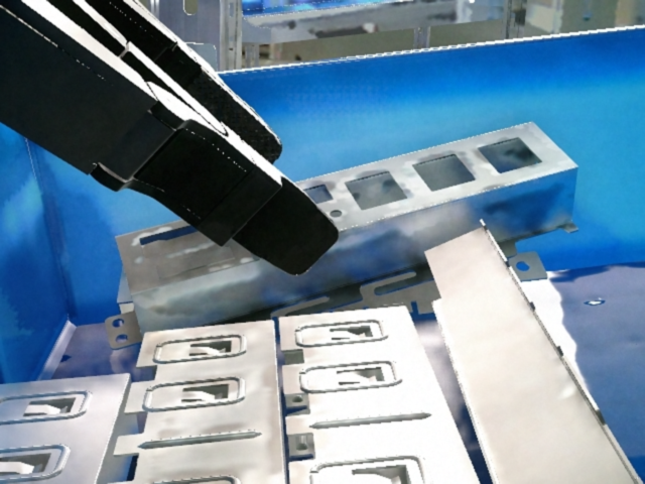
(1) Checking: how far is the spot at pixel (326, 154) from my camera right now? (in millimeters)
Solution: 296 mm
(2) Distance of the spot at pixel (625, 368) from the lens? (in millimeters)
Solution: 236 mm
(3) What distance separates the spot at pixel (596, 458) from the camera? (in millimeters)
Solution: 144 mm
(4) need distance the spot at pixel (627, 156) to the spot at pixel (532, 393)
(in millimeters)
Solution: 156 mm
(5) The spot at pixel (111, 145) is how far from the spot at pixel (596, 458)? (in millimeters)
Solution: 101 mm
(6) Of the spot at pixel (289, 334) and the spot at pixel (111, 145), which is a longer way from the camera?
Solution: the spot at pixel (289, 334)
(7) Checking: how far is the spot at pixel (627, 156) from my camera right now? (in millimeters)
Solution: 301 mm
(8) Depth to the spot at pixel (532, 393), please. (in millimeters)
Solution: 168 mm
